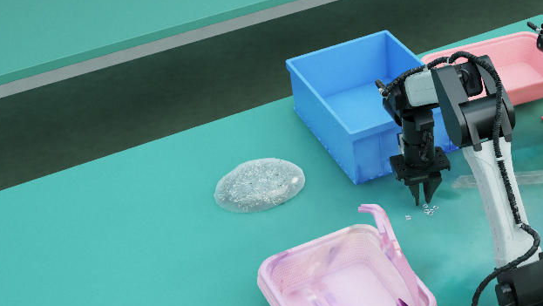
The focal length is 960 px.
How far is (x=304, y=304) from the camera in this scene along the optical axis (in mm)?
1592

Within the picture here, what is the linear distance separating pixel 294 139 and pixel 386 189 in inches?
10.95

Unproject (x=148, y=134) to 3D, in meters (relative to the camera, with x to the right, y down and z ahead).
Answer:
(-0.439, -0.065, 3.465)

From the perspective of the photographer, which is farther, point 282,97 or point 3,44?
point 282,97

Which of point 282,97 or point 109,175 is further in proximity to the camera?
point 282,97

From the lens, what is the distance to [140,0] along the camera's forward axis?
274.1 cm

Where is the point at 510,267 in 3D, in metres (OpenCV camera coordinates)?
(0.348, 0.167, 1.377)

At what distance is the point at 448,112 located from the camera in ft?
4.707

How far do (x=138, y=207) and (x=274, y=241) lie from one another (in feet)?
1.024

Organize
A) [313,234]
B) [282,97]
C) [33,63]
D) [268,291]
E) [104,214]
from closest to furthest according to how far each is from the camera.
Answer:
[268,291] < [313,234] < [104,214] < [33,63] < [282,97]

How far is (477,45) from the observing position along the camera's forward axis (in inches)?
85.38

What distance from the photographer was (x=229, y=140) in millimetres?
2100

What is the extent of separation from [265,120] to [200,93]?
5.035 feet

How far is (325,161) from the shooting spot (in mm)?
1990

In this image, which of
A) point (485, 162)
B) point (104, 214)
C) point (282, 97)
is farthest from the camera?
point (282, 97)

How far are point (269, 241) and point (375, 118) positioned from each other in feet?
1.439

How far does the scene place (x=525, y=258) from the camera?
136.6 centimetres

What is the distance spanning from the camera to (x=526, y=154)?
1.920 meters

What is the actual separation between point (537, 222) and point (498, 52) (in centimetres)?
56.7

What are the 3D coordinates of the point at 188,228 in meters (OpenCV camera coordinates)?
(-0.160, 0.147, 1.868)

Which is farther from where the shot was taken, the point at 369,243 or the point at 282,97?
the point at 282,97

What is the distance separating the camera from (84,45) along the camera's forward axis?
2.554 meters

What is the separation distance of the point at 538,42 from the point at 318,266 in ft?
2.184
